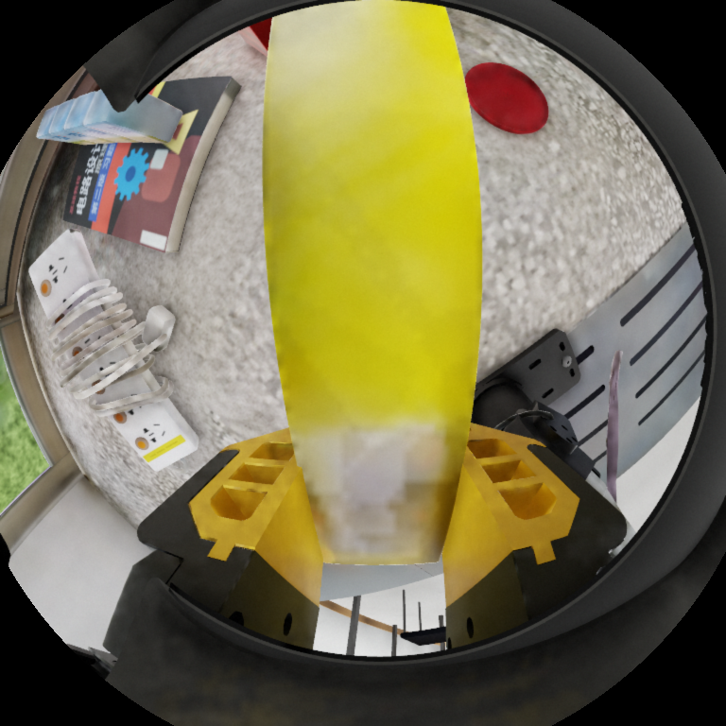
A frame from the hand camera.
How much approach distance remains between the fingertips and the white power strip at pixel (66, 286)? Around 10.6 centimetres
Determine the axial distance between the fingertips and the red round coaster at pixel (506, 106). Around 19.2 centimetres
How big is the sideways gap from the hand to the red round coaster, and which way? 11.7 centimetres to the right
How far forward along the gripper's axis does the light blue long box at pixel (161, 116) sit relative to the gripper's fingertips? Around 16.0 centimetres
Is the light blue long box at pixel (161, 116) positioned to the left or right of the gripper in this frame? Left
